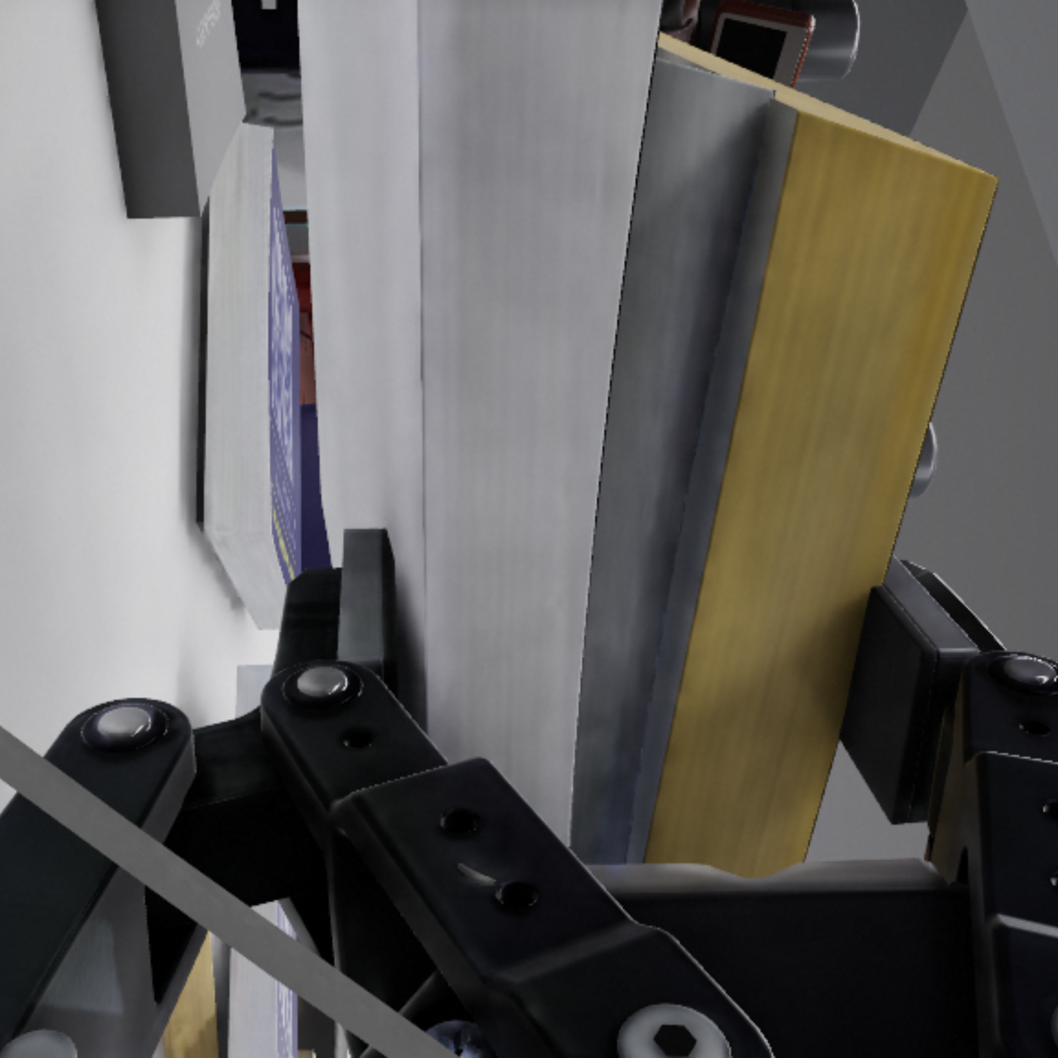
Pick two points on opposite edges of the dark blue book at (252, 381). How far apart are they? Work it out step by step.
Physical size ≈ 27.4 cm
Opposite edges: (252, 124), (252, 619)
Size in the image = 619 - 124 = 495 px
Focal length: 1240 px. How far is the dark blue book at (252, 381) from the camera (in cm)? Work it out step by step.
Distance from the camera = focal length × physical size / size in the image = 1240 × 27.4 / 495 = 68.6 cm
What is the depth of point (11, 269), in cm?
33.4
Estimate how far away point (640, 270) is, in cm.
12.9
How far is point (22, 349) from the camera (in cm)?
34.1
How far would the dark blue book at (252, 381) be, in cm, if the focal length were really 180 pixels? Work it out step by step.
Distance from the camera = focal length × physical size / size in the image = 180 × 27.4 / 495 = 10.0 cm
